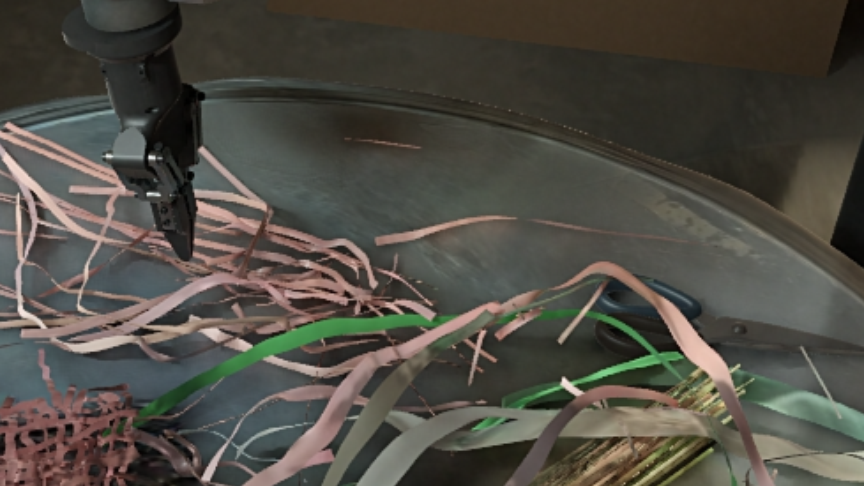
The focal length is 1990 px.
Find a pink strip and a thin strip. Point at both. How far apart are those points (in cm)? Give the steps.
Pink strip: at (32, 184), depth ~ 145.4 cm
Thin strip: at (87, 322), depth ~ 139.5 cm
Gap across the image ~ 10.6 cm
Depth gap = 145.4 - 139.5 = 5.9 cm
Total distance = sqrt(gap across the image**2 + depth gap**2) = sqrt(10.6**2 + 5.9**2) = 12.1 cm
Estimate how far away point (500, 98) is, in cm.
310.2
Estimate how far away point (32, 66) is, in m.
3.05
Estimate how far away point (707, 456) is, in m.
1.38
